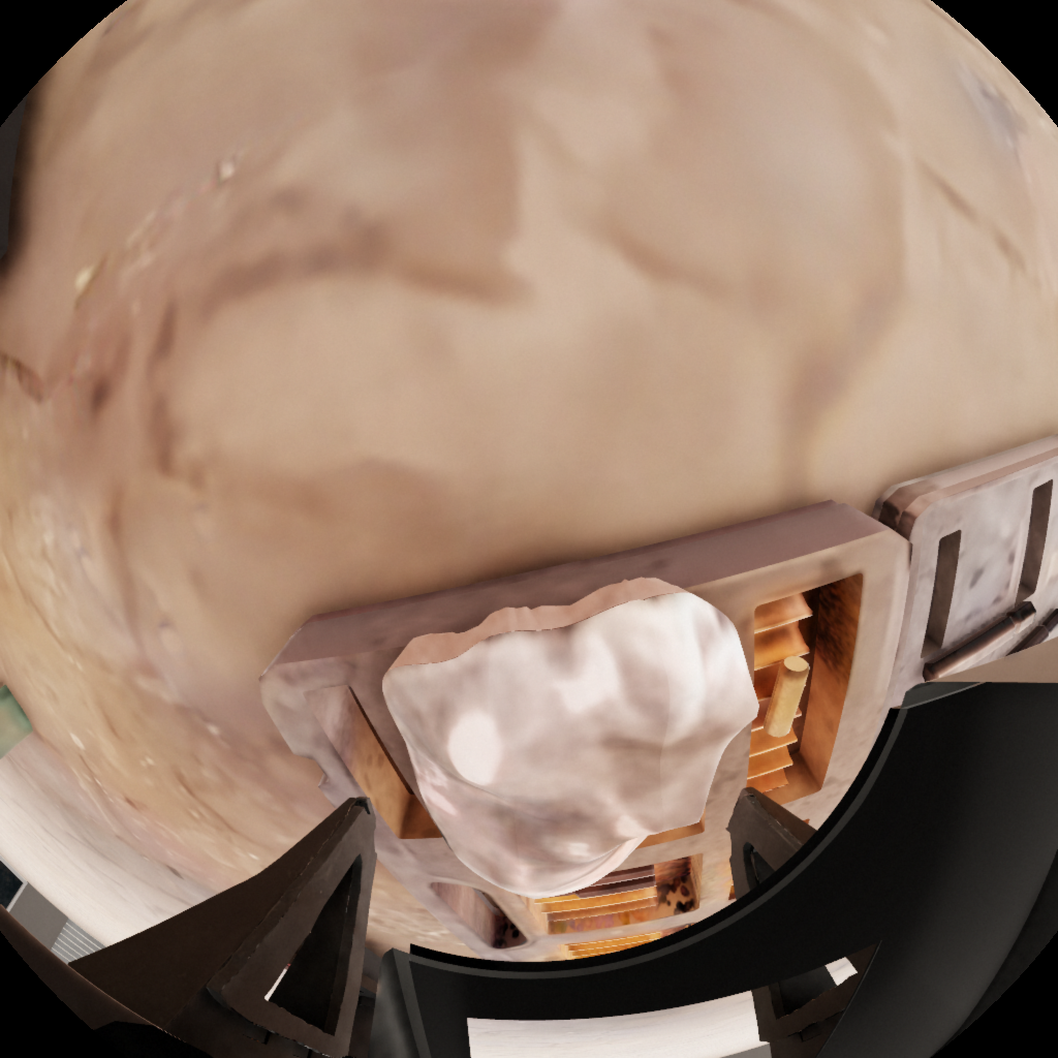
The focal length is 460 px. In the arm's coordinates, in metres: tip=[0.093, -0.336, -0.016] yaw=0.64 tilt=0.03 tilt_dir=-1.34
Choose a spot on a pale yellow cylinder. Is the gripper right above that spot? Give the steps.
Pale yellow cylinder: pixel (797, 667)
Going straight down, the gripper lands at: (553, 771)
Error right in the picture ≈ 0.068 m
Error up in the picture ≈ 0.024 m
Picture right, in the arm's axes = (cos(yaw), sin(yaw)) = (cos(0.64), sin(0.64)) = (0.802, 0.597)
Picture up, in the arm's axes = (-sin(yaw), cos(yaw)) = (-0.597, 0.802)
Move = error right × picture right + error up × picture up = 0.068 × (0.802, 0.597) + 0.024 × (-0.597, 0.802) = (0.040, 0.060) m
Goal = tip + move = (0.093, -0.336) + (0.040, 0.060) = (0.133, -0.276) m
Length of the move = √(0.040² + 0.060²) = 0.072 m
Lined up (within 0.02 m)? 0.072 ≥ 0.02, so no
